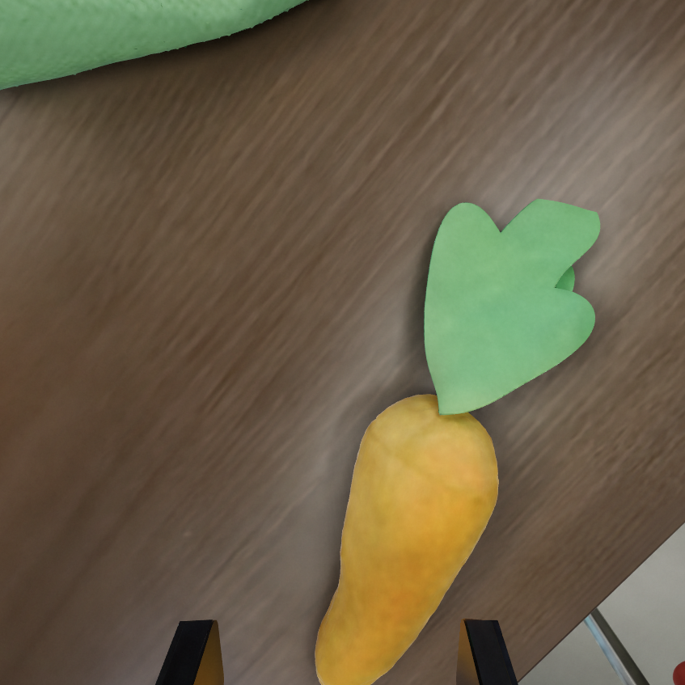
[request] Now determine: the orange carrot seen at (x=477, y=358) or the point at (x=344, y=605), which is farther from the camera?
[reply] the point at (x=344, y=605)
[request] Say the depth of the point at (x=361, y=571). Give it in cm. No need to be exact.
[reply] ~15 centimetres
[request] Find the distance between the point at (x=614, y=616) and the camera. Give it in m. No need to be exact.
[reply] ~1.02 metres
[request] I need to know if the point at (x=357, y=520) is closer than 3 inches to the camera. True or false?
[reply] false
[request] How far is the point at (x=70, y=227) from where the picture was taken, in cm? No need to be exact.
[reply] ~15 centimetres
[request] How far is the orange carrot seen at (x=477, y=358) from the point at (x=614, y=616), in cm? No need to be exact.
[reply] ~115 centimetres
